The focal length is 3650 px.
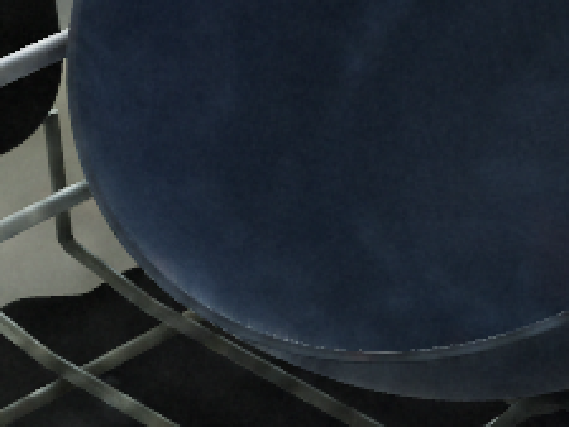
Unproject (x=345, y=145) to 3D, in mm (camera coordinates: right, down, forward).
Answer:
(13, -15, 779)

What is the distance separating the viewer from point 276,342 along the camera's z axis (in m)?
0.688

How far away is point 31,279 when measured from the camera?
89.8 centimetres

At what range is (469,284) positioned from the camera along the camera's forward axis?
2.468 feet

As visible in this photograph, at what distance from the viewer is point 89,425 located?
805 millimetres

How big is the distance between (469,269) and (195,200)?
58 millimetres

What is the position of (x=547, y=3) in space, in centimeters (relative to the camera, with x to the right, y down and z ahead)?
(5.6, -4.4, 77.5)

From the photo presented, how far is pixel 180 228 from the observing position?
743 mm

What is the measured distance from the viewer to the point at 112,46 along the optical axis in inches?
29.60

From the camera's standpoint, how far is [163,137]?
0.757m

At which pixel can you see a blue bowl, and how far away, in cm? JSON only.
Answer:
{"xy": [426, 127], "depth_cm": 77.4}

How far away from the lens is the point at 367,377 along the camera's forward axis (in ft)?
2.262

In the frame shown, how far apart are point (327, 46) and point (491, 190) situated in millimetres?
54

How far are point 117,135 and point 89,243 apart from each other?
17.2 cm
